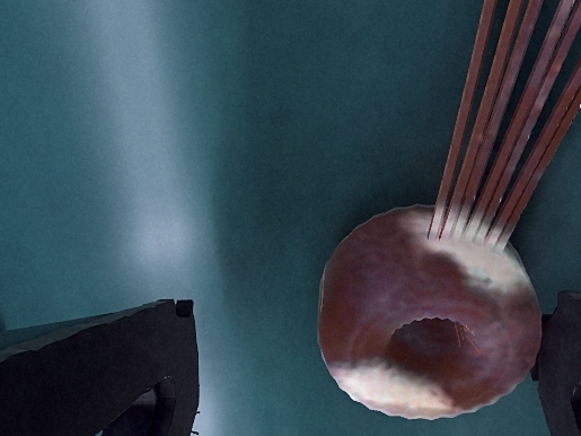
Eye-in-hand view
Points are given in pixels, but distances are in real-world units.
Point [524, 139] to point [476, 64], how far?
1.1 cm
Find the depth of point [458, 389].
7.6 cm
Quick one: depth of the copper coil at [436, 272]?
6.5 cm
